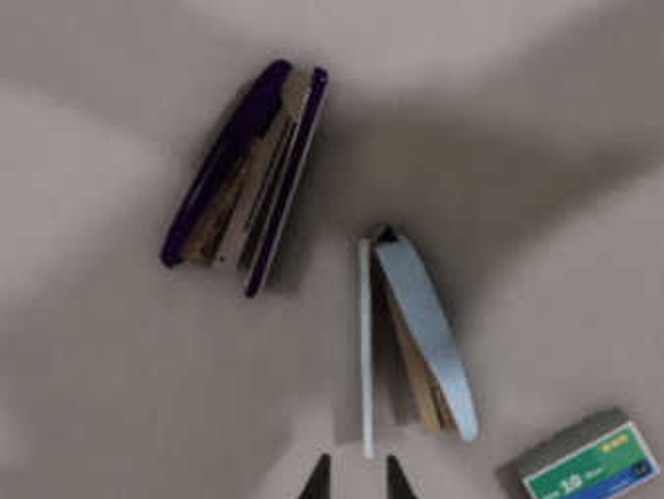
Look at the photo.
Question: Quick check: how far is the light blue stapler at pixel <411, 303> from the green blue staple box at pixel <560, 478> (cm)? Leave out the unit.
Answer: 10.2

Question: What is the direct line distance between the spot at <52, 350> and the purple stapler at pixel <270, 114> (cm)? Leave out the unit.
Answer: 14.4

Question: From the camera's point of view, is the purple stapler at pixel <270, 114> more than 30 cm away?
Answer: no

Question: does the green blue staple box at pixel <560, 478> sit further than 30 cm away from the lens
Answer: no

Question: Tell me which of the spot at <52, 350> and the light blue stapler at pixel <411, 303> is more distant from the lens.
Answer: spot at <52, 350>

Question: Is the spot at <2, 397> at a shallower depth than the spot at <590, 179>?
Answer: no

